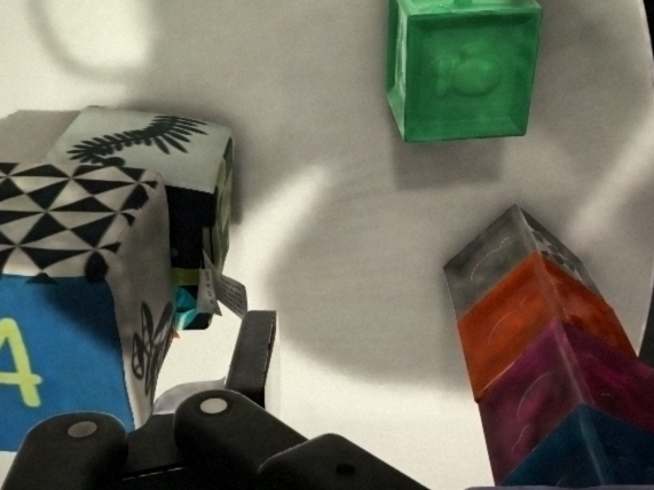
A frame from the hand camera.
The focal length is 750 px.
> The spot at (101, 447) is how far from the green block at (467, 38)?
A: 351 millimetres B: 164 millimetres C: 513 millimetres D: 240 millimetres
D: 240 millimetres
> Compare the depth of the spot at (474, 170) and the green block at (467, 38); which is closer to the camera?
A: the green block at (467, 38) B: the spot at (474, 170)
A: the green block at (467, 38)
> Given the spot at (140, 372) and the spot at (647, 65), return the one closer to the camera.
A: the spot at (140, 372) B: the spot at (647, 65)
A: the spot at (140, 372)
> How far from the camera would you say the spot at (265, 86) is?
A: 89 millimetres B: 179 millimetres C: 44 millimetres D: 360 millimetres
D: 360 millimetres
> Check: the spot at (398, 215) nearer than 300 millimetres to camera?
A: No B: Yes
A: No
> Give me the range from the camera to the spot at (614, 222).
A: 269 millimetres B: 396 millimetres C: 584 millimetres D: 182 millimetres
B: 396 millimetres
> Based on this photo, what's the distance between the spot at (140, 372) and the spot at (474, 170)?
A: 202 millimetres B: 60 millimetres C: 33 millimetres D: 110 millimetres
A: 202 millimetres
